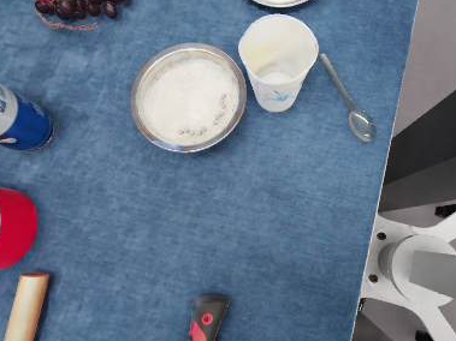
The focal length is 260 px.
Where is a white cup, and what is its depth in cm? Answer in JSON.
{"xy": [286, 59], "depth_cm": 31.4}
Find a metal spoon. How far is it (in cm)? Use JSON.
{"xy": [356, 121], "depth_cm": 32.9}
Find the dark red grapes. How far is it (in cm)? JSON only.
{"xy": [66, 6], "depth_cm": 34.6}
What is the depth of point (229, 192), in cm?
32.1
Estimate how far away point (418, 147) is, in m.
0.54
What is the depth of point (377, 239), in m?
0.80
